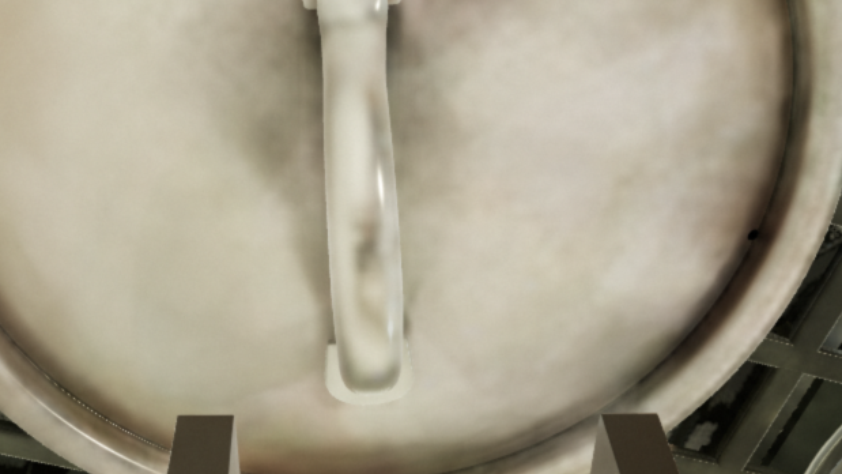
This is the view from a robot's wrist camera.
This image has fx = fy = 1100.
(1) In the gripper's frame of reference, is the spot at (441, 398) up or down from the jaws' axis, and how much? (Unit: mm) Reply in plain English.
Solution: The TCP, moving up or down in the gripper's own frame to center on the spot at (441, 398), needs to go 61 mm down.
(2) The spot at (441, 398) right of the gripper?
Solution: Yes
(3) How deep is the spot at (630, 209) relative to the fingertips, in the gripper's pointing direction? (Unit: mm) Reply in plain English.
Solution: Counting only the direction the gripper points, the spot at (630, 209) is ahead of the jaw tips by 88 mm.
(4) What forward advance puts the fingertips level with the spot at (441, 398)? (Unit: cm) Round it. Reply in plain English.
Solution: The forward distance from the fingertips along the tool axis to the spot at (441, 398) is 9 cm.
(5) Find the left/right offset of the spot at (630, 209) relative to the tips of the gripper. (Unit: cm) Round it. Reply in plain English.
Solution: Compared with the fingertips, the spot at (630, 209) sits off to the side by 5 cm right.
